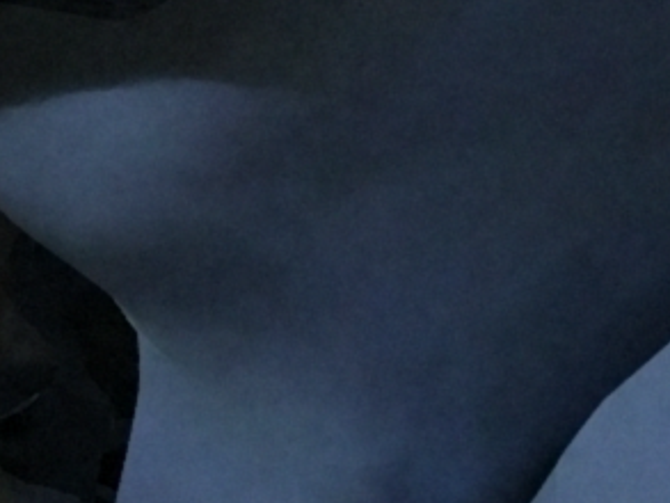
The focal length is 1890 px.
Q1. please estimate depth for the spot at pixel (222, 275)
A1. I'd estimate 114 millimetres.

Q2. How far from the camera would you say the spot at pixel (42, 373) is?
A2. 169 millimetres or so.

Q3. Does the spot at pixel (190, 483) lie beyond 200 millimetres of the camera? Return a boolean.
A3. false

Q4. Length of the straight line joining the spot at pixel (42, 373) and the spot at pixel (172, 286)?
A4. It comes to 58 millimetres.

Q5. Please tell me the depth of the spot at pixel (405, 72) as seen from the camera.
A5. Depth: 116 millimetres.

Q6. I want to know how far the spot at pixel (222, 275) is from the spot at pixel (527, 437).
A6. It's about 28 millimetres.

